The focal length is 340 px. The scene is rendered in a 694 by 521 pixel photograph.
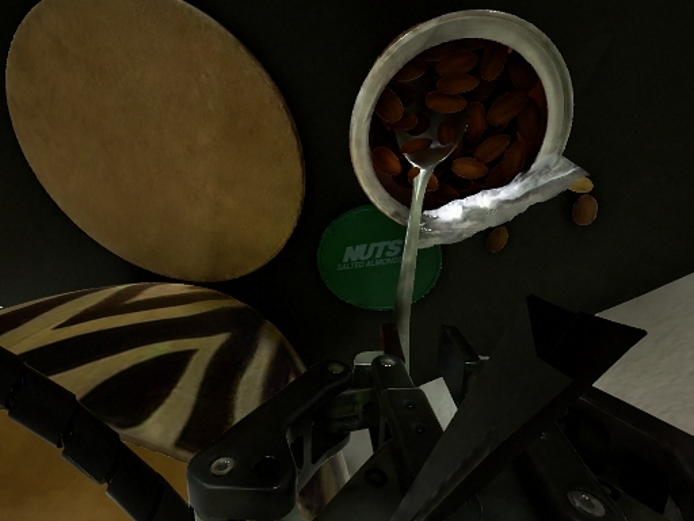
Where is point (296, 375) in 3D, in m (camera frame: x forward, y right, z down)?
(0.212, -0.032, 0.071)

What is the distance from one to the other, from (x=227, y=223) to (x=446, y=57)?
0.166 m

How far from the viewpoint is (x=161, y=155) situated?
21.1 centimetres

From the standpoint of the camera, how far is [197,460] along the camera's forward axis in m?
0.074

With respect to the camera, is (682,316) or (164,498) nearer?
(164,498)

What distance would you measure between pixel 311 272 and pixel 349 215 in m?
0.062

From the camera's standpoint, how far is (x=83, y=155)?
21.7cm

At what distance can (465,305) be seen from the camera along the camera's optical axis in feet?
0.870

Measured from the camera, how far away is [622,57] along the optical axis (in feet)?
0.547

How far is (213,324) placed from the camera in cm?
19.1

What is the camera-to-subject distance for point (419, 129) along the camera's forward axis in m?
0.158

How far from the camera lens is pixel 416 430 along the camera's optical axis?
0.082 meters

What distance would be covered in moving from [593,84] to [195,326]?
0.241 m

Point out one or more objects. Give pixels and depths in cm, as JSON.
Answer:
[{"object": "spilt almond", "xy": [590, 209], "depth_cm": 20.3}, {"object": "spoon", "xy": [407, 263], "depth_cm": 16.1}, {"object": "round tan board", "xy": [185, 205], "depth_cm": 23.0}]

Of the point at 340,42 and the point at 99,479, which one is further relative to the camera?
the point at 340,42

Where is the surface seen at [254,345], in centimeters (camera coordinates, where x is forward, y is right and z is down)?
(19.9, -5.4, 4.9)

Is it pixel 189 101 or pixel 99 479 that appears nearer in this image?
pixel 99 479

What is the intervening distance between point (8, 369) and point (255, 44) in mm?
174
